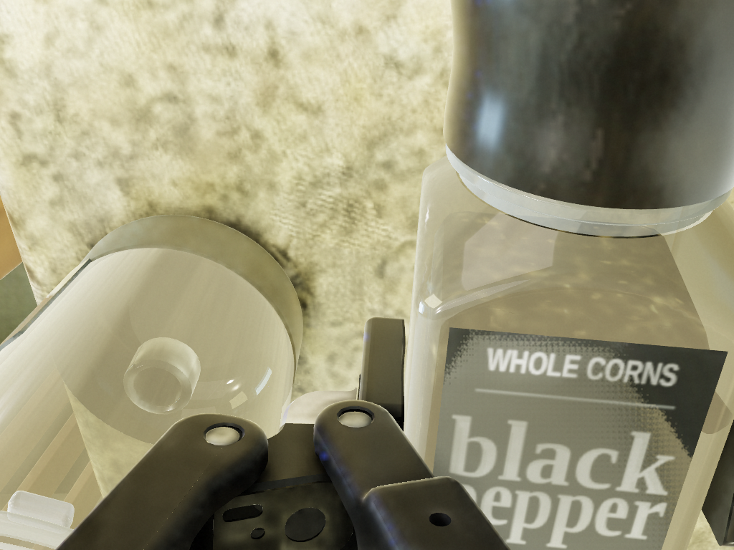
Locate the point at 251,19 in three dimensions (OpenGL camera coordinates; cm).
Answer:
(-3.1, 6.9, -22.5)

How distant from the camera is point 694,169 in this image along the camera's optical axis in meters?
0.11

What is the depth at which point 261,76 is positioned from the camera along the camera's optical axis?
232 millimetres

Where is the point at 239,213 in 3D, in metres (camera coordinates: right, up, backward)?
(-0.039, 0.019, -0.255)

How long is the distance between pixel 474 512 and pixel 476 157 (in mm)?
52

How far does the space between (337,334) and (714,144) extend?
0.18m

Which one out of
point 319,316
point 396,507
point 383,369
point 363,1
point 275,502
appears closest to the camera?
point 396,507

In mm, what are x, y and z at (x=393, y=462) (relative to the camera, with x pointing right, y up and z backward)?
(3, -25, -110)

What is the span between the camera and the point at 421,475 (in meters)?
0.11

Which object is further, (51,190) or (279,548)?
(51,190)

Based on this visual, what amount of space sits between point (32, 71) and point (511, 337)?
175 millimetres

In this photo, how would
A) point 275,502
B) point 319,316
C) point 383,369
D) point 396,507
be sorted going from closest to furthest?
point 396,507, point 275,502, point 383,369, point 319,316

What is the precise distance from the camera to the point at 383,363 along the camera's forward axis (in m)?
0.14

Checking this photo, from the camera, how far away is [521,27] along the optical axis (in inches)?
4.18

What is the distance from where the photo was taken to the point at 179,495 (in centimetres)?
10.2

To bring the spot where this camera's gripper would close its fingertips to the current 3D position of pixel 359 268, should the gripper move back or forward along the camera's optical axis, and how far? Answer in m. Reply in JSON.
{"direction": "forward", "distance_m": 0.092}

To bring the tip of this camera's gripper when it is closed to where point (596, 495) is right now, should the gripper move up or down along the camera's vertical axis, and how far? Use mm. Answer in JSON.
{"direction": "down", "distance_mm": 18}

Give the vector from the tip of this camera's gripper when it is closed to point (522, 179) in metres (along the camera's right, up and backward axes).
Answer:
(-0.012, 0.031, 0.053)

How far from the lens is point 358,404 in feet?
0.40

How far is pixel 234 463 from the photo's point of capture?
0.11 m

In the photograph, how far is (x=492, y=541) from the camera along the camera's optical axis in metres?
0.09

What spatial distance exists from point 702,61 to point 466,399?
59 mm

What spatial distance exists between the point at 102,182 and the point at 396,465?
0.17 metres

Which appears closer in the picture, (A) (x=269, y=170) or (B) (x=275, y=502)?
(B) (x=275, y=502)

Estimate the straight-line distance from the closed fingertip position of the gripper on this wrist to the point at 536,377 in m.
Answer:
0.04

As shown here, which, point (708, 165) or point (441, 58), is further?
point (441, 58)

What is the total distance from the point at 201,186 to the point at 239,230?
0.02m
